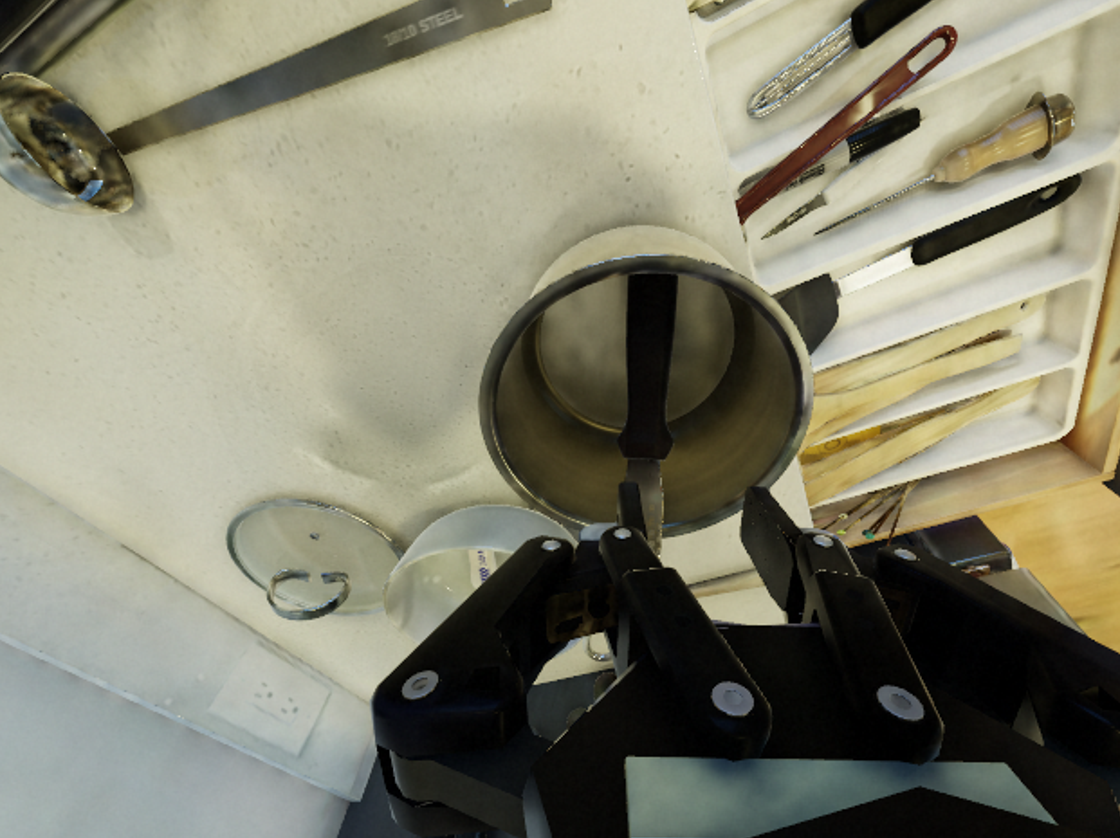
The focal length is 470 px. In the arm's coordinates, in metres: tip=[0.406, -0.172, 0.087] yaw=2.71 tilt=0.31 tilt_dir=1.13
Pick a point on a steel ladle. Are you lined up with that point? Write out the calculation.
Steel ladle: pixel (26, 145)
Where the gripper would land: (658, 354)
Offset right in the image ≈ -0.332 m
Offset up in the image ≈ 0.094 m
Image right, in the arm's axes = (cos(yaw), sin(yaw)) = (cos(2.71), sin(2.71)) = (-0.908, 0.418)
Image up, in the arm's axes = (-sin(yaw), cos(yaw)) = (-0.418, -0.908)
Move = offset right * image right + offset up * image up = -0.332 * (-0.908, 0.418) + 0.094 * (-0.418, -0.908) = (0.262, -0.224) m
Target = tip + move = (0.406, -0.172) + (0.262, -0.224) = (0.668, -0.396) m
Length of the move = sqrt(0.262^2 + (-0.224)^2) = 0.345 m
Lined up (within 0.02 m)? 0.345 >= 0.02, so no
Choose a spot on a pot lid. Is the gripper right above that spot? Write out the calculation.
Pot lid: pixel (318, 572)
Where the gripper would land: (658, 354)
Offset right in the image ≈ -0.301 m
Offset up in the image ≈ -0.246 m
Image right, in the arm's axes = (cos(yaw), sin(yaw)) = (cos(2.71), sin(2.71)) = (-0.908, 0.418)
Image up, in the arm's axes = (-sin(yaw), cos(yaw)) = (-0.418, -0.908)
Move = offset right * image right + offset up * image up = -0.301 * (-0.908, 0.418) + (-0.246) * (-0.418, -0.908) = (0.376, 0.098) m
Target = tip + move = (0.406, -0.172) + (0.376, 0.098) = (0.782, -0.074) m
Length of the move = sqrt(0.376^2 + 0.098^2) = 0.389 m
Lined up (within 0.02 m)? 0.389 >= 0.02, so no
